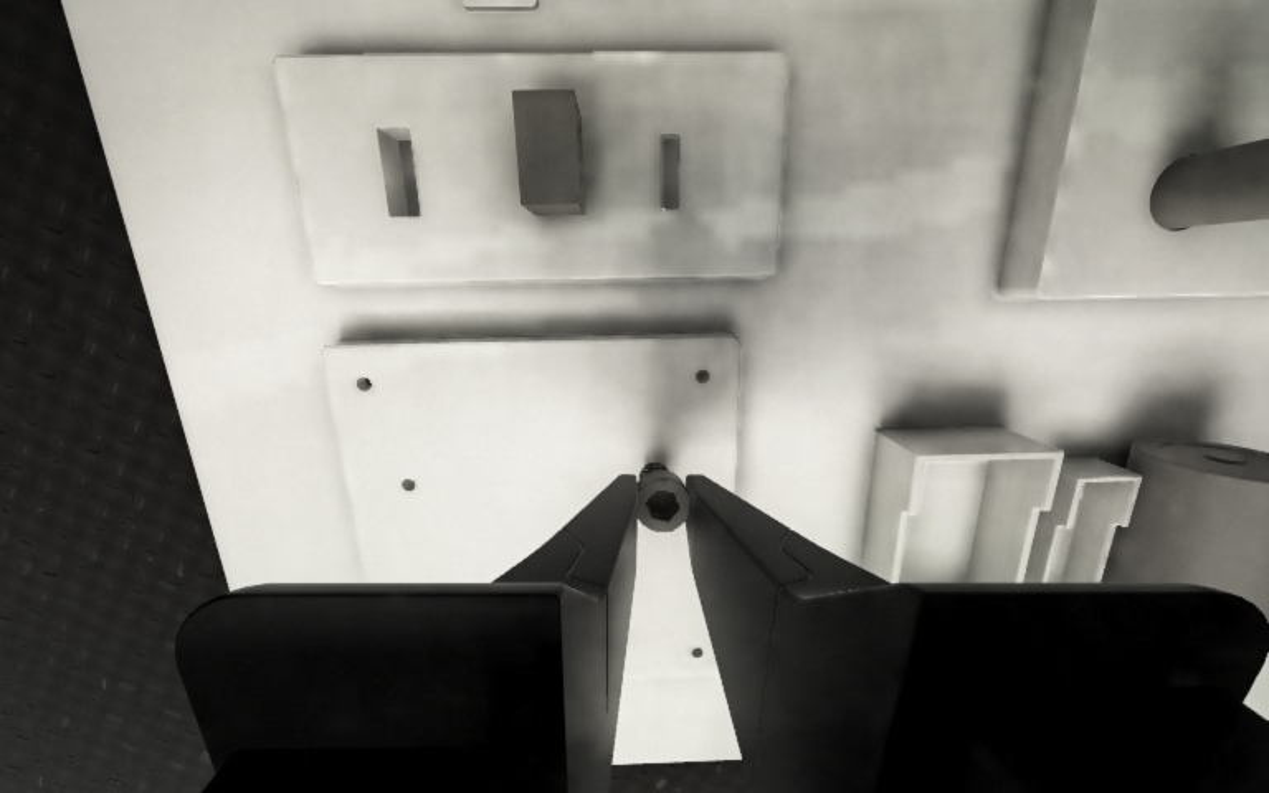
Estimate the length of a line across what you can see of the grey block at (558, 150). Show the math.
Physical size ≈ 1.4 cm
Endpoints: (517, 154), (583, 149)
Apparent size = sqrt((583 - 517)^2 + (154 - 149)^2) = 66 px
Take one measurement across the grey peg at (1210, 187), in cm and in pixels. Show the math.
Physical size ≈ 1.6 cm
Endpoints: (1207, 152), (1214, 224)
Apparent size = sqrt((1214 - 1207)^2 + (224 - 152)^2) = 72 px
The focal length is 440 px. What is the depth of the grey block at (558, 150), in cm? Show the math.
Depth = focal length * physical size / apparent size = 440 * 1.4 / 66 = 9.3 cm
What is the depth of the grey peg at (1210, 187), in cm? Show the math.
Depth = focal length * physical size / apparent size = 440 * 1.6 / 72 = 9.8 cm
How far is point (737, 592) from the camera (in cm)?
6.9
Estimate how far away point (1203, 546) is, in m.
0.115
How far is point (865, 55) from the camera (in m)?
0.109
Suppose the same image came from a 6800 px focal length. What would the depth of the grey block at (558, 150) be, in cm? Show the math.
Depth = focal length * physical size / apparent size = 6800 * 1.4 / 66 = 144.2 cm
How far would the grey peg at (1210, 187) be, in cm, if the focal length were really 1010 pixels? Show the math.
Depth = focal length * physical size / apparent size = 1010 * 1.6 / 72 = 22.4 cm
